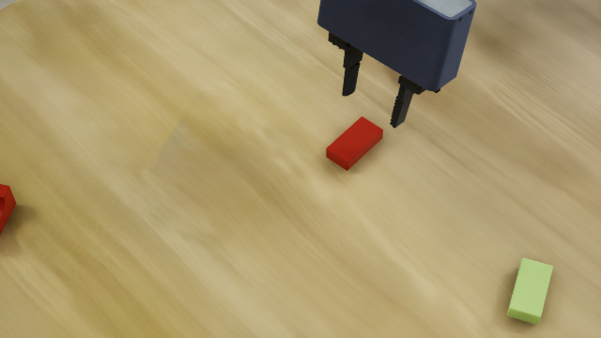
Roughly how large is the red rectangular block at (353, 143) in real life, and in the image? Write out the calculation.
Actual size ≈ 6.3 cm
Opposite edges: (333, 162), (375, 124)
Size in pixels = √((375 - 333)² + (162 - 124)²) = 57 px
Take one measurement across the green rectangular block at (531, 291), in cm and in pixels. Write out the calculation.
Actual size ≈ 3.0 cm
Opposite edges: (514, 287), (546, 295)
Size in pixels = √((546 - 514)² + (295 - 287)²) = 33 px
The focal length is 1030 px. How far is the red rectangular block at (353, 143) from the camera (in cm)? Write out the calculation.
Depth = focal length · actual size / size in pixels = 1030 · 6.3 / 57 = 113.8 cm
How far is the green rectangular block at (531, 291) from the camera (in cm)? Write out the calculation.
Depth = focal length · actual size / size in pixels = 1030 · 3.0 / 33 = 93.6 cm
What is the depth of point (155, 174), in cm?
107.9
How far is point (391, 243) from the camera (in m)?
1.02
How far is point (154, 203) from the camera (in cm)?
105.6
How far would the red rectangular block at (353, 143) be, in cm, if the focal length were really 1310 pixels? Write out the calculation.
Depth = focal length · actual size / size in pixels = 1310 · 6.3 / 57 = 144.8 cm
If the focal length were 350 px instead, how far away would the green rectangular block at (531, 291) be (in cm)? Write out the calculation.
Depth = focal length · actual size / size in pixels = 350 · 3.0 / 33 = 31.8 cm
